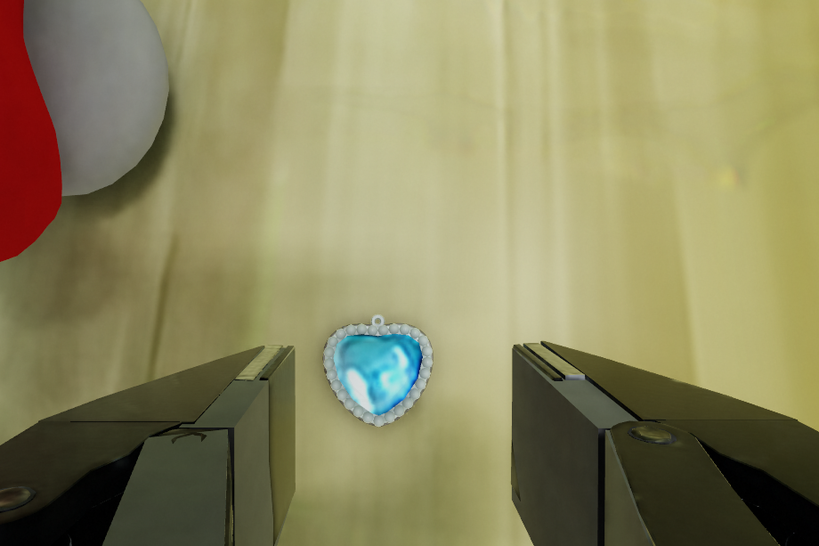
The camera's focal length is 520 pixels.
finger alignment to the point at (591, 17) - right by 8 cm / up by 11 cm
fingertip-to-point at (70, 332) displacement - left by 10 cm / up by 0 cm / forward by 7 cm
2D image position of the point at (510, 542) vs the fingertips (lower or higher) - lower
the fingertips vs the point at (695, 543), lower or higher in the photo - higher
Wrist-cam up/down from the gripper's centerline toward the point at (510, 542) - down
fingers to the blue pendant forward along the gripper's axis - 6 cm
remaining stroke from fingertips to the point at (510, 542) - 5 cm
